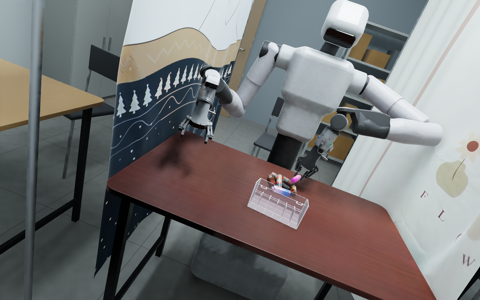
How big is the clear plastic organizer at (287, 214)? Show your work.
Real size ≈ 17.4 cm
Edges: (252, 191), (304, 215)
Size in the image = sqrt((304 - 252)^2 + (215 - 191)^2) = 57 px
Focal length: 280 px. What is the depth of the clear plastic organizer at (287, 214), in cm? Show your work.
Depth = focal length * real size / size in the image = 280 * 17.4 / 57 = 85.5 cm
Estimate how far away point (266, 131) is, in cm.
265.5
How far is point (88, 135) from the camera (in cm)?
138.9
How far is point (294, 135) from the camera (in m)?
1.25
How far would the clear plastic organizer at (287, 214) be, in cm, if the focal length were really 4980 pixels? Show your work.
Depth = focal length * real size / size in the image = 4980 * 17.4 / 57 = 1520.2 cm
